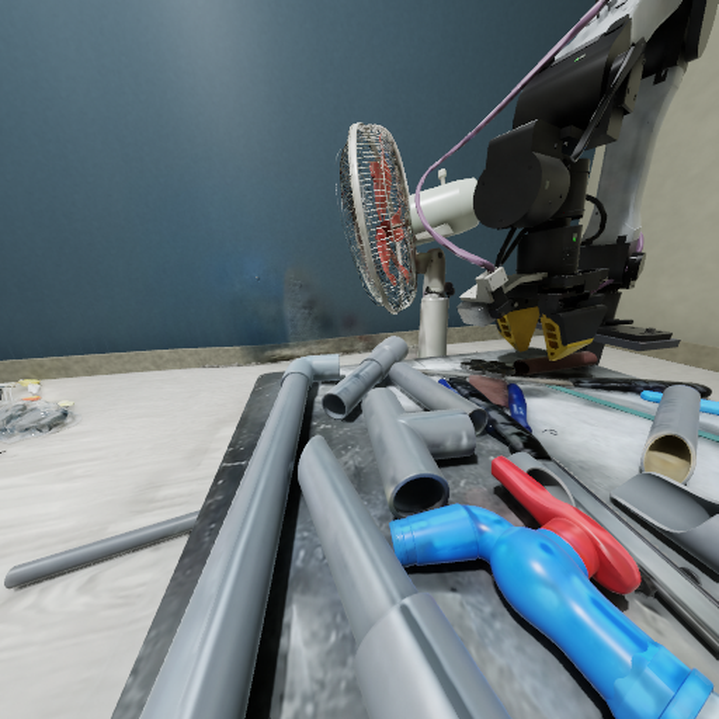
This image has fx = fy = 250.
Prompt: Now find how far the thin gray pipe seen at [79, 558] is from the pipe tap assembly seen at [579, 548].
Response: ~60.4 centimetres

Prompt: What's the camera depth reading for the thin gray pipe seen at [79, 558]?
Response: ~36.6 centimetres

Prompt: What's the straight distance from the gray pvc tee fitting seen at [443, 438] over to the point at [413, 159]?
Response: ~138.0 centimetres

Prompt: Please report the distance between the lens and the gray pvc tee fitting seen at [443, 438].
Response: ~16.4 centimetres

Prompt: Of the point at [608, 186] and the standing fan seen at [436, 347], is the latter farther from the camera? (yes/no)
Response: Yes

